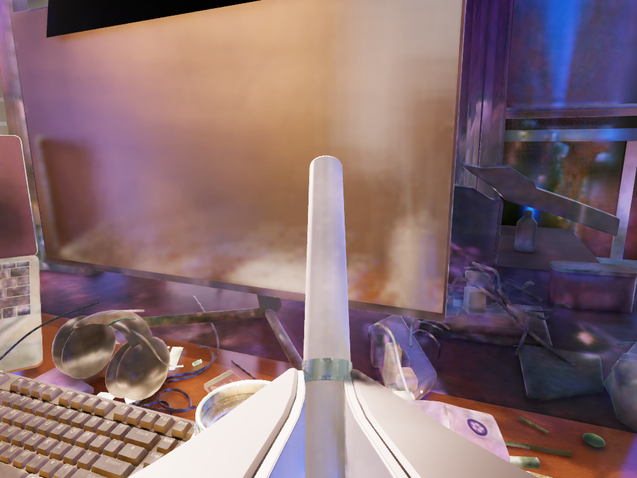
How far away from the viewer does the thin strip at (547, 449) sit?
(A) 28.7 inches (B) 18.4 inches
B
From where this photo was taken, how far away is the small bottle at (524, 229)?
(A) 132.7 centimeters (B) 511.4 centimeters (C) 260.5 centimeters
A
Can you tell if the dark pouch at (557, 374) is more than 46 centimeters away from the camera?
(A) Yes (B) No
A
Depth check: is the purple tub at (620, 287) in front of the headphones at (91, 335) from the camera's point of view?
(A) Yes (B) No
B
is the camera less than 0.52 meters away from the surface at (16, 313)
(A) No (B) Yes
A
